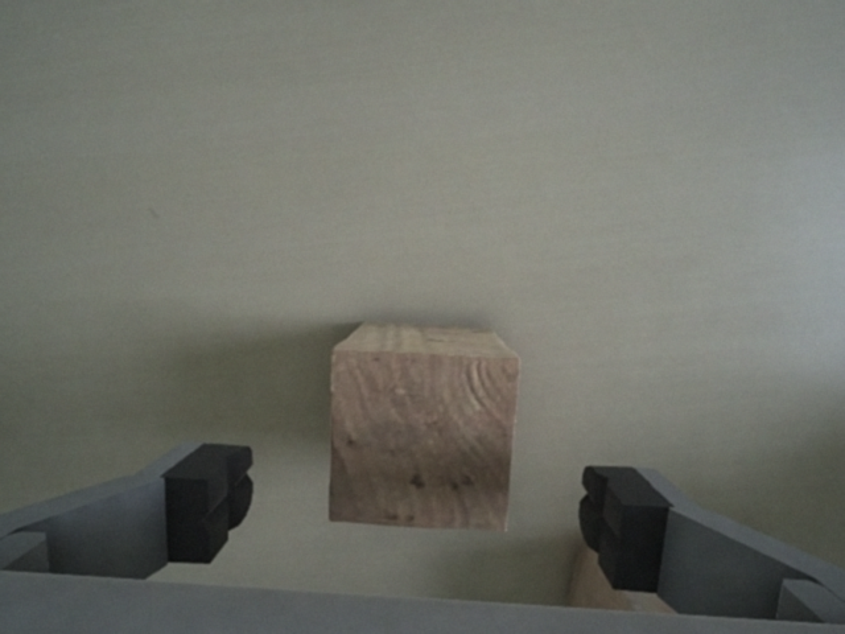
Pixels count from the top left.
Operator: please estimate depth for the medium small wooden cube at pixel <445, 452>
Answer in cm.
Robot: It's roughly 9.8 centimetres from the lens.
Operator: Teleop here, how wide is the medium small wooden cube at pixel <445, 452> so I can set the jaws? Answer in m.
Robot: It measures about 0.049 metres.
